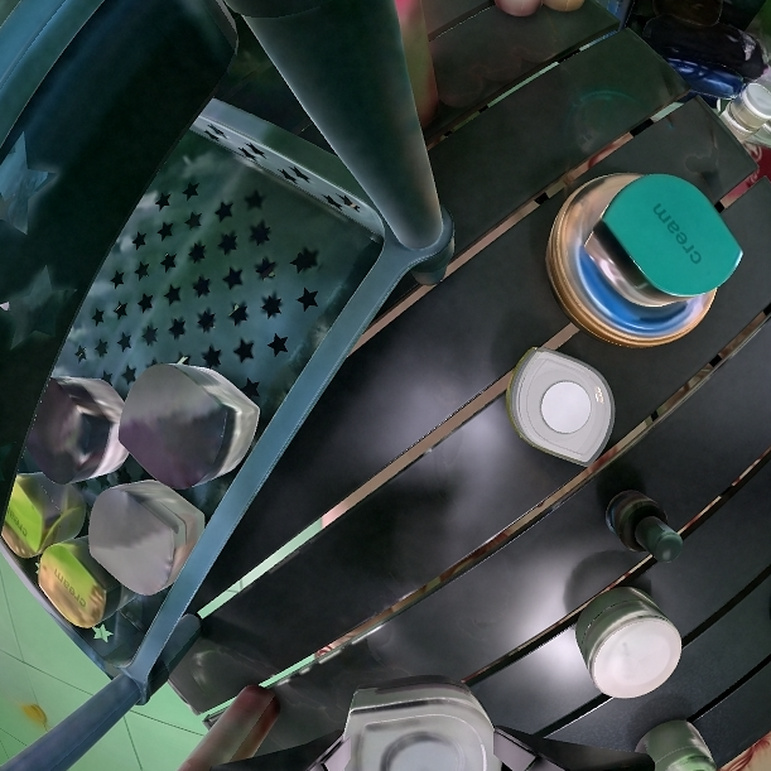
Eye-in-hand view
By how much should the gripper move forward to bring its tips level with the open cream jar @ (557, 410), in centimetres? 3.7
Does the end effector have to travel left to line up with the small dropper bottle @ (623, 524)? nope
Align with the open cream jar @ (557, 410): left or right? right
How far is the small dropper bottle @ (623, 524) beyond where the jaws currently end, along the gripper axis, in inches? 2.0
